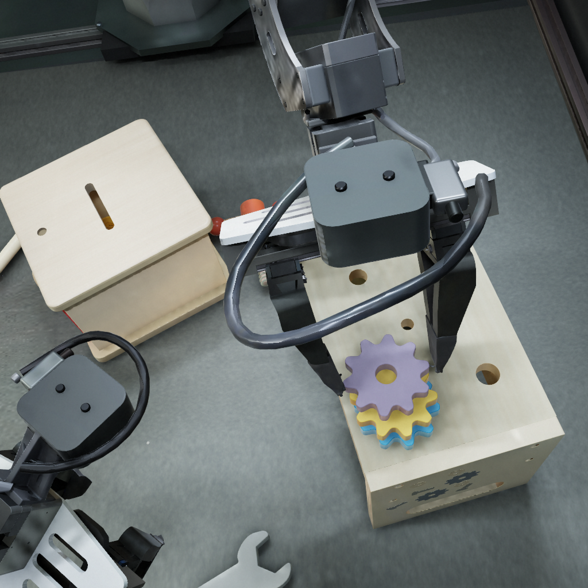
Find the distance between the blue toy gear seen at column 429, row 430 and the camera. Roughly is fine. ~42 cm
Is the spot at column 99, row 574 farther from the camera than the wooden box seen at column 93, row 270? No
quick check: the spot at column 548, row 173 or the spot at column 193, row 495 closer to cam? The spot at column 193, row 495
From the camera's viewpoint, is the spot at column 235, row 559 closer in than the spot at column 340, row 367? No
